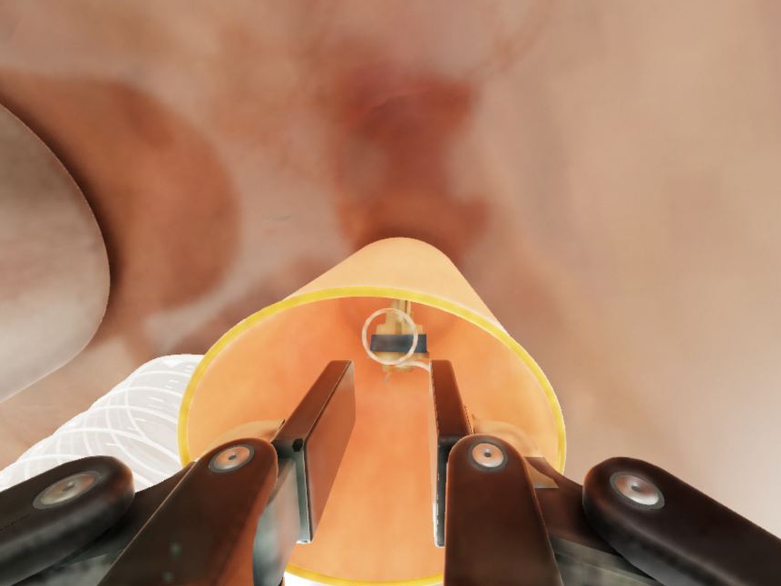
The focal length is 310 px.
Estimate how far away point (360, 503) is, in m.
0.090
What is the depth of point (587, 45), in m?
0.112
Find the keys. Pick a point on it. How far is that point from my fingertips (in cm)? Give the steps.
Where the fingertips would meet: pixel (390, 391), depth ≈ 9.3 cm
Keys: pixel (405, 345), depth ≈ 12.7 cm
Ahead = object depth - fingertip depth = 12.7 - 9.3 = 3.4 cm
Right of the fingertips ≈ 0.3 cm
Down from the fingertips ≈ -0.4 cm
Total distance = sqrt(ahead^2 + right^2 + down^2) = sqrt(3.4^2 + 0.3^2 + (-0.4)^2) = 3.4 cm
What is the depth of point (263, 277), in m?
0.140
